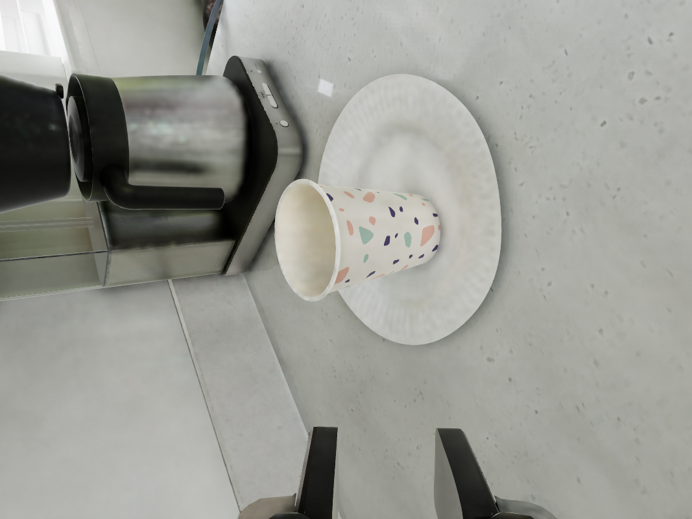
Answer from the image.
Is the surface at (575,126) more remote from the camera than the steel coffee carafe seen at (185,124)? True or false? false
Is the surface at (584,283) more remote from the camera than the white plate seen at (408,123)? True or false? false
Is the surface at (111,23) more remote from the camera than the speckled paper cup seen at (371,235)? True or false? true
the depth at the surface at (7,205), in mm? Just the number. 461
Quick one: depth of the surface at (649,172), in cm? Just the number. 26.6
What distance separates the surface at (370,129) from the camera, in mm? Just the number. 438
